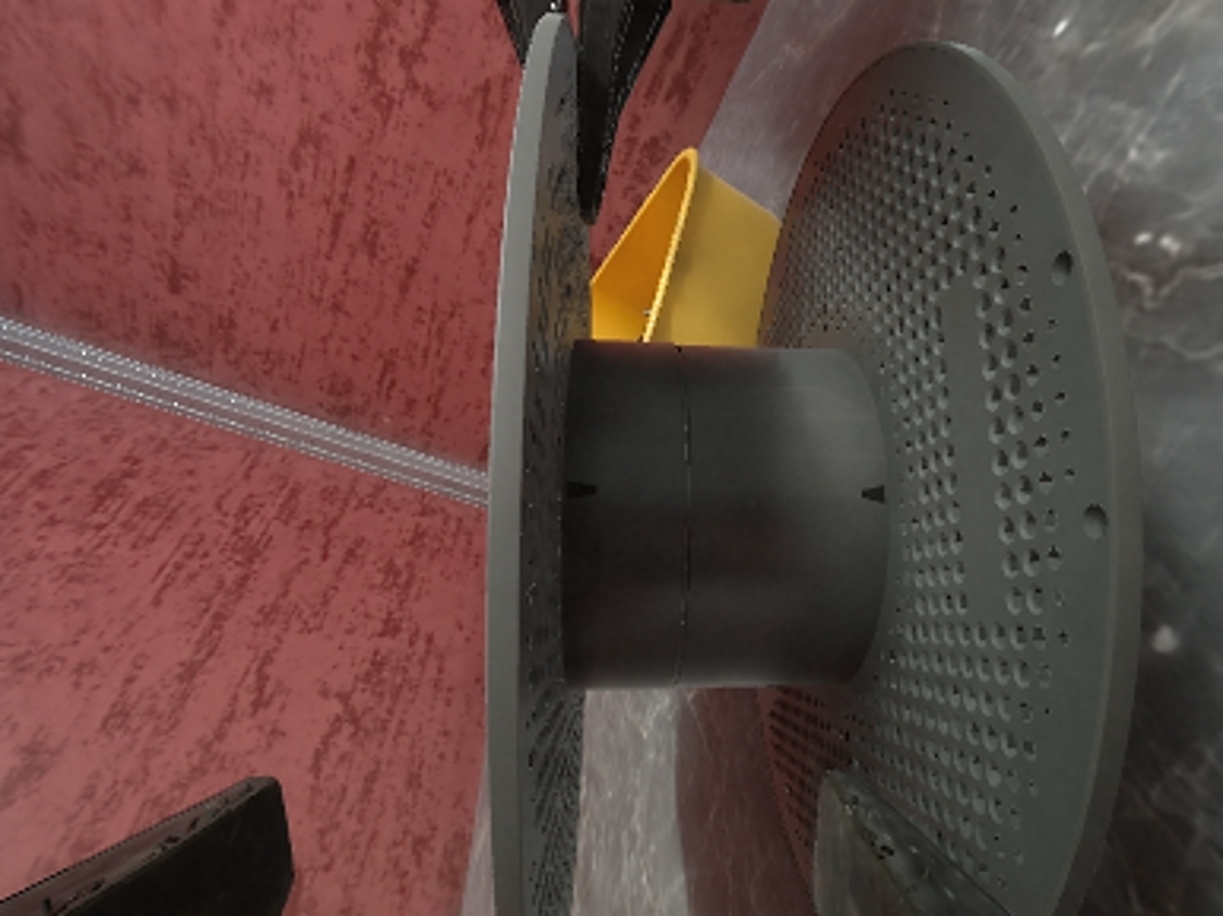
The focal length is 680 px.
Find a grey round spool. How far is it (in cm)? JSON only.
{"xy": [933, 530], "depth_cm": 11.2}
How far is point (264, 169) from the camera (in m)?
0.681
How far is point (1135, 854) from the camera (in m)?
0.122
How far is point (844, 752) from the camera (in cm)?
15.2
